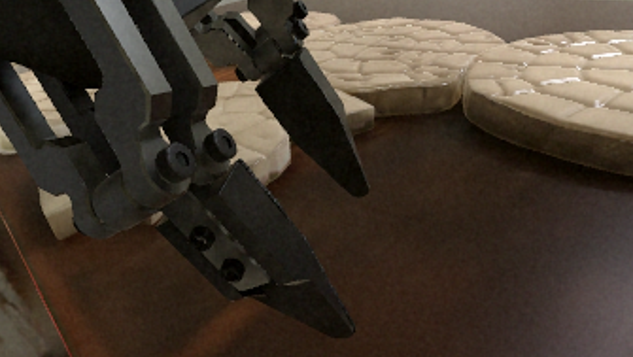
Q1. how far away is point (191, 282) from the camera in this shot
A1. 20.5 cm

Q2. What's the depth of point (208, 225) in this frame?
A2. 7.7 cm

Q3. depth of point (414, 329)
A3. 18.3 cm

